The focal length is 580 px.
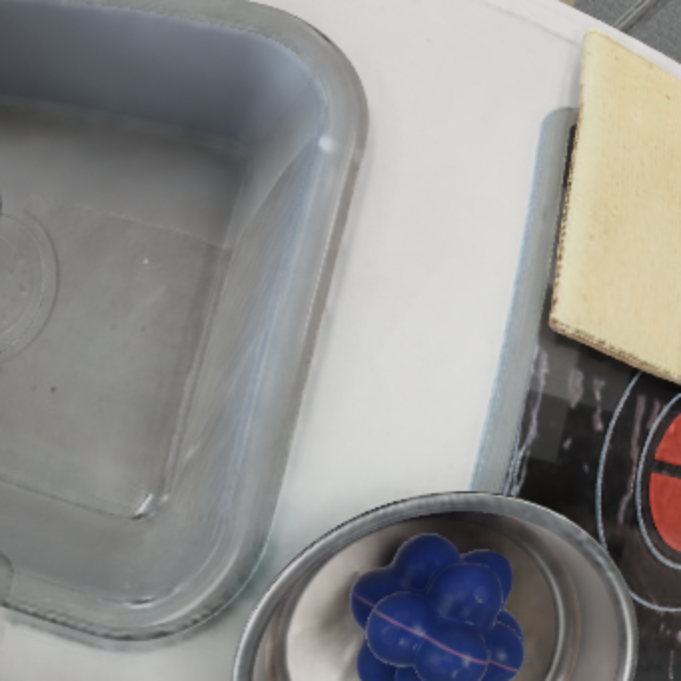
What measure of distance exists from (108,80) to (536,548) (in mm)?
205

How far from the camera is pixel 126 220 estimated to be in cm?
20.6

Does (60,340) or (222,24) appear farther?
(60,340)

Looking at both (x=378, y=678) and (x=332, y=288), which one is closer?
(x=378, y=678)

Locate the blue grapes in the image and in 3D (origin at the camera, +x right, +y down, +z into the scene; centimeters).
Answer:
(454, 634), at (2.5, 6.2, 11.1)

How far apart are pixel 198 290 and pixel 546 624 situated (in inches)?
6.34

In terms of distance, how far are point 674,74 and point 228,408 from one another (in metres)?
0.195

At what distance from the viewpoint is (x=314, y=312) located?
0.472ft

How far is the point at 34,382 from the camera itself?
0.644ft

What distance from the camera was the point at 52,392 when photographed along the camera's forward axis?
19.7 cm

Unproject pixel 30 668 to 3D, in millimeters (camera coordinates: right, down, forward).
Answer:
(-88, 92, 130)

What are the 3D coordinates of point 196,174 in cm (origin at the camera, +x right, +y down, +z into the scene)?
(-5.5, -6.3, 21.1)

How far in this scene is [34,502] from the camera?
18.3 cm

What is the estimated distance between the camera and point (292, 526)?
0.144 m

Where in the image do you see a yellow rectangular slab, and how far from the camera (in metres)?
(642, 294), 0.153 metres

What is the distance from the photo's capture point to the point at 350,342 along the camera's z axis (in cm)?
15.0

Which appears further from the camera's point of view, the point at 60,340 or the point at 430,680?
the point at 60,340

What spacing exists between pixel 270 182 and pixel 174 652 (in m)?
0.146

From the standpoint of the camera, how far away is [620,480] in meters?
0.155
